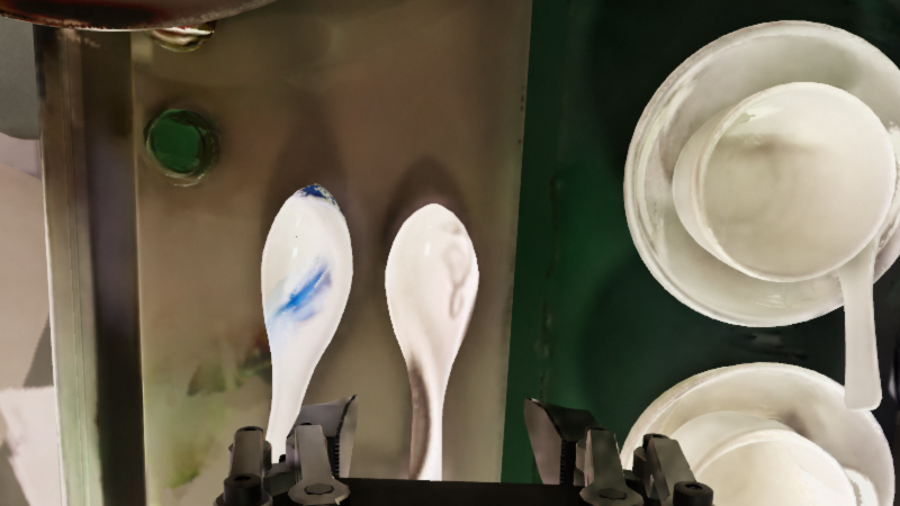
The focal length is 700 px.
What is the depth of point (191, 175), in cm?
27.5
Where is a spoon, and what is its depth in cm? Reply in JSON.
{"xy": [867, 391], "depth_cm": 25.0}
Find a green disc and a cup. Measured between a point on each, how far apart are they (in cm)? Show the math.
Green disc: pixel (195, 153), depth ≈ 27.0 cm
Cup: pixel (792, 202), depth ≈ 29.6 cm
Difference in the image plane ≈ 24.4 cm
Depth difference = 29.6 − 27.0 = 2.6 cm
Straight-line distance = √(difference in the image plane² + depth difference²) = √(24.4² + 2.6²) = 24.5 cm
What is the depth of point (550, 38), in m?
0.305
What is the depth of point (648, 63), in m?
0.306
